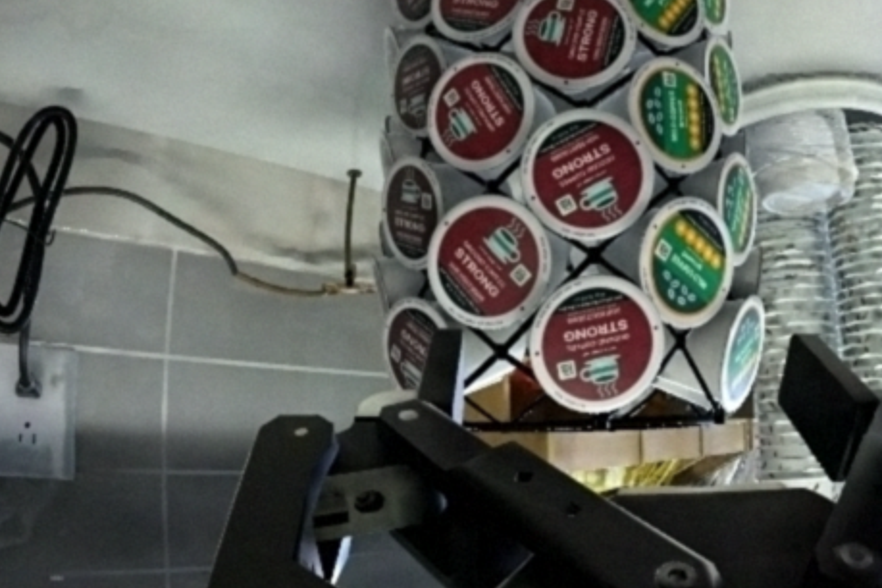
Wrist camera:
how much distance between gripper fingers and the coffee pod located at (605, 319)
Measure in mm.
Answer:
56
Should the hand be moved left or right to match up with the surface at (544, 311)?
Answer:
left
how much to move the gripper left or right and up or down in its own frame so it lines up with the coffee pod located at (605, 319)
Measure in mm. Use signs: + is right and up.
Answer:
[5, -17]
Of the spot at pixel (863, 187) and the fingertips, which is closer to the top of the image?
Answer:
the spot at pixel (863, 187)
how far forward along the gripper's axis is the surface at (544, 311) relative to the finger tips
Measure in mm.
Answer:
54
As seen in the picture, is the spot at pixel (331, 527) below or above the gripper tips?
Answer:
below
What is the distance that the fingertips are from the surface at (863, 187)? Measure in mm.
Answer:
435
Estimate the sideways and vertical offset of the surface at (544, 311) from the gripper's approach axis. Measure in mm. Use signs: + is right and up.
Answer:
[-17, -14]
